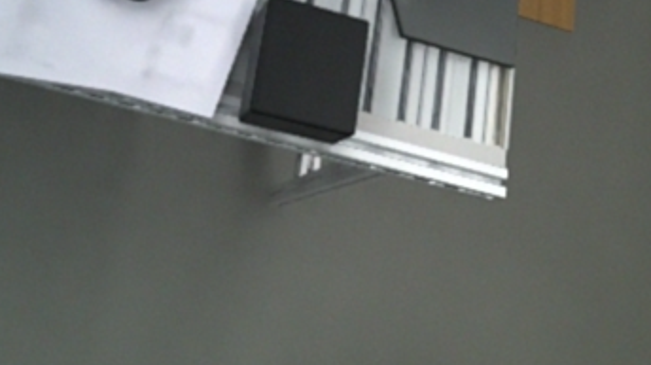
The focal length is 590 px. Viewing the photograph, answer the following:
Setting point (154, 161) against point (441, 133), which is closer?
point (441, 133)

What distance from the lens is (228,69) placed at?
0.561 m

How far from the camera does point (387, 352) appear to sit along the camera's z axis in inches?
56.09

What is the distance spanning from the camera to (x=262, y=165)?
1.365 meters

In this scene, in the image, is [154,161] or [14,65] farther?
[154,161]

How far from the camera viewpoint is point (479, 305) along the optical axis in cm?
153.6

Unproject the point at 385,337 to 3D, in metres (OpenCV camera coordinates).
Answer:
(0.124, 0.353, 1.428)

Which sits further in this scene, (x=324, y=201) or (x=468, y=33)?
(x=324, y=201)

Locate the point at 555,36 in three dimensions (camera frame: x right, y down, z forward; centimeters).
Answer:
(61.7, -40.8, 174.9)

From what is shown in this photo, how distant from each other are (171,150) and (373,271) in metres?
0.550

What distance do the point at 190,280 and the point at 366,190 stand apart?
0.473m

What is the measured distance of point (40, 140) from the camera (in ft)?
3.860

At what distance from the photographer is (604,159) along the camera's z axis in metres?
1.750

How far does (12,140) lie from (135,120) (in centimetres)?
26.2

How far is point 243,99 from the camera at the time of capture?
22.16 inches

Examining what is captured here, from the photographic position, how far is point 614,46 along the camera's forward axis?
182.4 centimetres

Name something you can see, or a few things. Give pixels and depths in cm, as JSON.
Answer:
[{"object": "black box", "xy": [311, 72], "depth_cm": 55.3}]

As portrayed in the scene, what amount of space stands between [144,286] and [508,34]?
0.877 m
